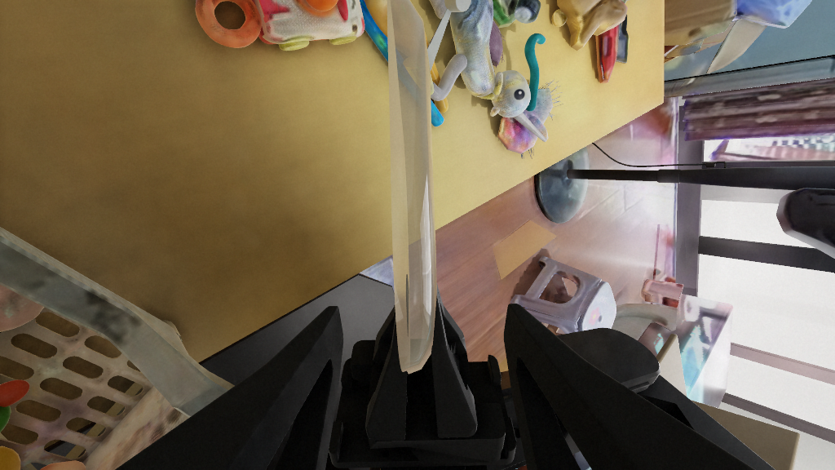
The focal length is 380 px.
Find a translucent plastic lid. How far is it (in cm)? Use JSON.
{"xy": [413, 241], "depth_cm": 10.7}
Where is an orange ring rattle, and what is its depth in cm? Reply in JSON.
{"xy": [248, 33], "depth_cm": 27.0}
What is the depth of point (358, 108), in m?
0.37
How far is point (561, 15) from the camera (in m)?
0.54
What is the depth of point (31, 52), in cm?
22.3
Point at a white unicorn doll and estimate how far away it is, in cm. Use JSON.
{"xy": [483, 48], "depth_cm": 40.5}
